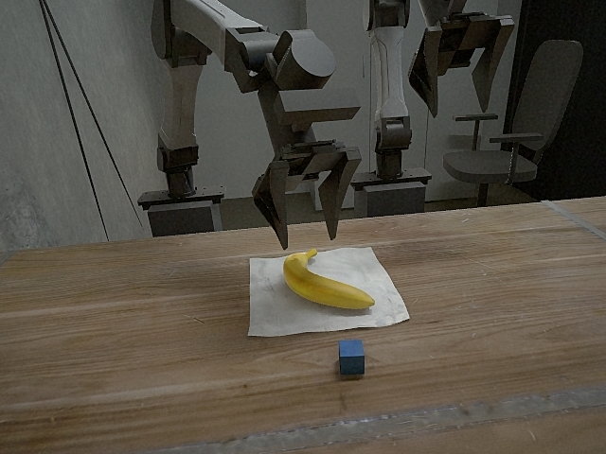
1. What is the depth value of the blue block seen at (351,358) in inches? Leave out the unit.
16.9
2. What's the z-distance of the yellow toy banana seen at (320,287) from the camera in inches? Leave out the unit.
21.1
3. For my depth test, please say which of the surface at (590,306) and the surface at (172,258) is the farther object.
surface at (172,258)
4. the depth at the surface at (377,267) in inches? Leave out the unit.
24.9
